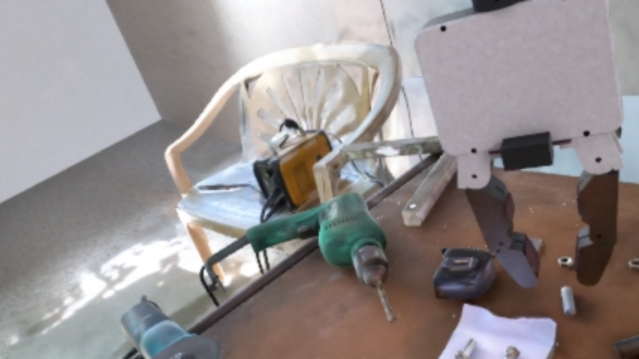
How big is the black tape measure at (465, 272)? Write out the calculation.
Physical size: about 7.1 cm
Edge pixels: (435, 272), (496, 272)
Size in the image = 496 - 435 = 61 px
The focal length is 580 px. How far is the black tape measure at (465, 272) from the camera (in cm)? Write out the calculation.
Depth = focal length * physical size / size in the image = 580 * 7.1 / 61 = 67.5 cm
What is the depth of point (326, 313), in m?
0.756
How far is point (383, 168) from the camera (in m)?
1.789
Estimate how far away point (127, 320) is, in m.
0.794
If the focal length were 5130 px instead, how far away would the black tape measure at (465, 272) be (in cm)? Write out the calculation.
Depth = focal length * physical size / size in the image = 5130 * 7.1 / 61 = 597.1 cm
